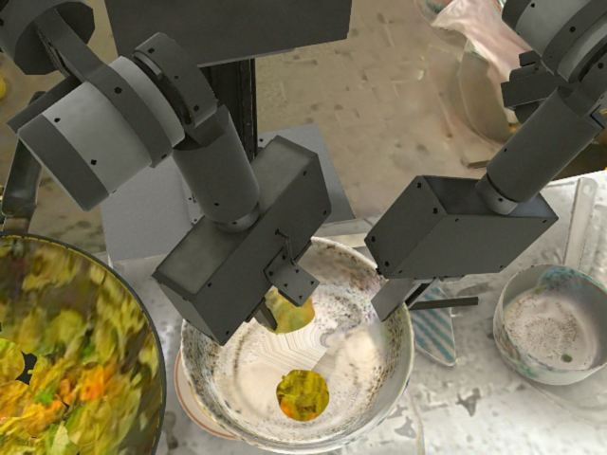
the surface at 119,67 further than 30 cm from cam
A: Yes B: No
A
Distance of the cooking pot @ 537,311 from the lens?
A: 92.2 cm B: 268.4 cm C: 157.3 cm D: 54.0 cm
A
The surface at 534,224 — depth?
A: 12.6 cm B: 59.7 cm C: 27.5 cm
B
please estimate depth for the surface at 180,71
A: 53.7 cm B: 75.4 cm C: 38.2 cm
C
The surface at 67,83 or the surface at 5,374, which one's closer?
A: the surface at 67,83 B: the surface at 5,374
A
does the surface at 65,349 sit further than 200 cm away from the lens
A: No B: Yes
A
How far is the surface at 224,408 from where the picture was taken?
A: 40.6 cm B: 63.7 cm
B
